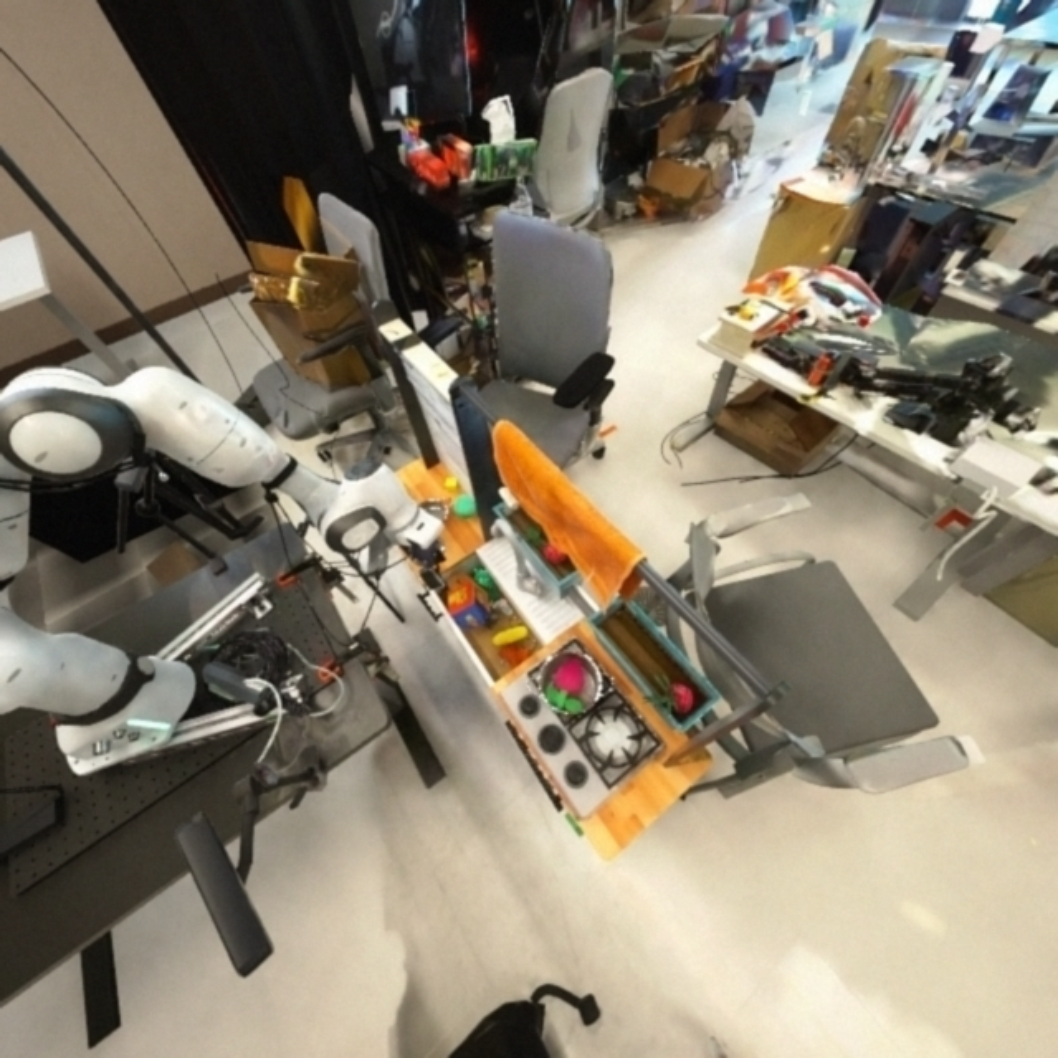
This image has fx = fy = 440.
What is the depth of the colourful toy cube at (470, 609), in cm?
111.0
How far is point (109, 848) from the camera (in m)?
0.78
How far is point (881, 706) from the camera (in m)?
1.02
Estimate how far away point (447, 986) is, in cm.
115.5
